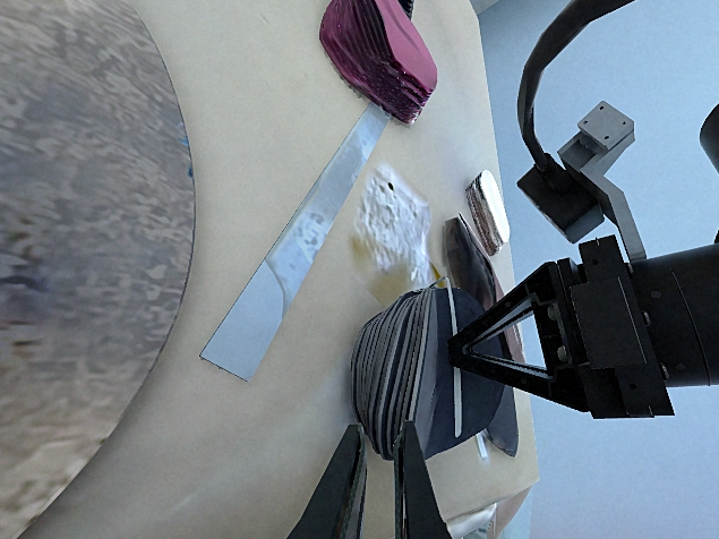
Operator: Next, the distance between the steel ruler located at 237,353 and the point at 68,325. Measure in metres. Answer in JSON.
Robot: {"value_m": 0.061}
Operator: Could you estimate how much farther the point at 256,207 is from the camera than the steel ruler located at 237,353 in metres? Answer in JSON.
Robot: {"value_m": 0.026}
Operator: Distance between the point at 255,515 and the point at 256,207 please
Measure in metres. Answer in JSON.
Robot: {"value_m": 0.141}
Operator: Of the point at 133,455 and the point at 255,515, which is a longer way from the camera? Answer in JSON.
Robot: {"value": "point at 255,515"}
Operator: Depth reading at the point at 68,325 in metres? Answer in JSON.
Robot: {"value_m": 0.114}
